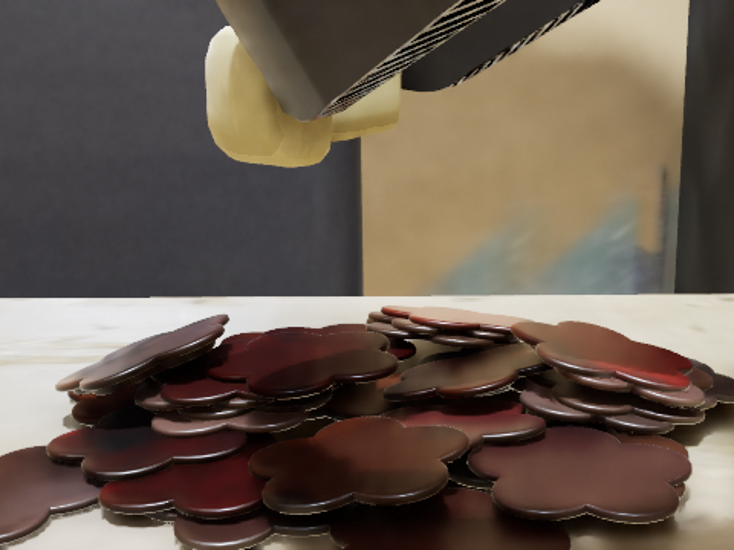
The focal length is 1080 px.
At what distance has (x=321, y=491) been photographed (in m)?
0.185

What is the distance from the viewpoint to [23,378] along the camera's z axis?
0.273 m

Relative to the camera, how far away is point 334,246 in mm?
468

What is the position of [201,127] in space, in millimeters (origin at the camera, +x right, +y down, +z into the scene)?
(-69, -61, 447)

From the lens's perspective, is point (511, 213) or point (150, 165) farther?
point (511, 213)

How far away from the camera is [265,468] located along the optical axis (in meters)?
0.198

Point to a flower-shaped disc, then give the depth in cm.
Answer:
(587,483), 19.2 cm

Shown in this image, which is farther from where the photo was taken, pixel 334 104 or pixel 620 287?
pixel 620 287

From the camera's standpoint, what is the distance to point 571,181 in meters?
0.941

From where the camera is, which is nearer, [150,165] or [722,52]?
[150,165]

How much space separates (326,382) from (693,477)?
0.244 feet

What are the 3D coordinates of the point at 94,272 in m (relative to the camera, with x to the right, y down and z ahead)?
(-0.115, -0.001, 0.457)

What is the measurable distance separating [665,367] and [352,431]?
7.1 centimetres

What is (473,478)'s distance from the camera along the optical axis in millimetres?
204

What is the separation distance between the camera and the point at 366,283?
0.944 meters

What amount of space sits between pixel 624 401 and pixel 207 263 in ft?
0.876

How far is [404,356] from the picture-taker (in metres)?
0.262

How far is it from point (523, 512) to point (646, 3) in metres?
0.810
